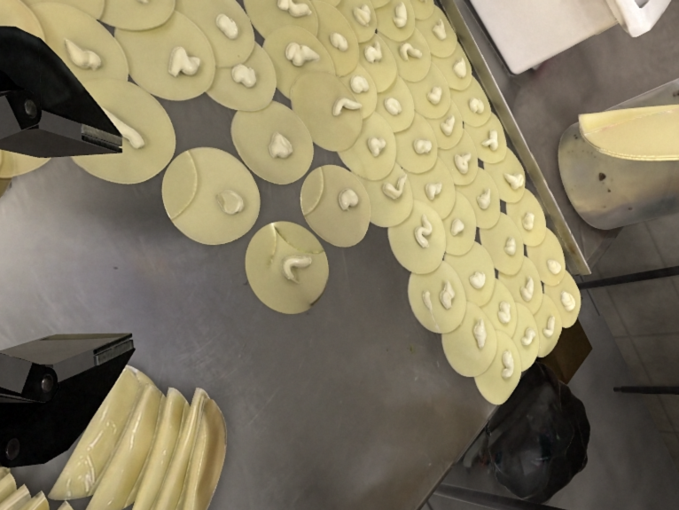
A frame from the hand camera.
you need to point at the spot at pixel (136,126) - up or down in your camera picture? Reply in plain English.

In my own camera frame, to point at the spot at pixel (136,126) I have to go up.

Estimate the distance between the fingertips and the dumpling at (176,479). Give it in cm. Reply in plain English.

The separation between the fingertips and the dumpling at (176,479) measures 25.1 cm.

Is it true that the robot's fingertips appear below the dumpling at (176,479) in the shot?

No.

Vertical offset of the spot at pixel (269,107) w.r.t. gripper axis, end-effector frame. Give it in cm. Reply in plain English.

On the wrist cam picture, the spot at pixel (269,107) is away from where the fingers aim, vertically, by 12.8 cm up.

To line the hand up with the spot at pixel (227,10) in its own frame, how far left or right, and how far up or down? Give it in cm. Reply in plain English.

To line the gripper up with the spot at pixel (227,10) in its own frame, it should move 6.0 cm left and 22.2 cm up.

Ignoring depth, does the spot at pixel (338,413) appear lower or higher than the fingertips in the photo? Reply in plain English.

In the photo, the spot at pixel (338,413) appears lower than the fingertips.

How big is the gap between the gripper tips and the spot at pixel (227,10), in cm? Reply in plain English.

Measured at the fingertips, my distance to the spot at pixel (227,10) is 40.3 cm.

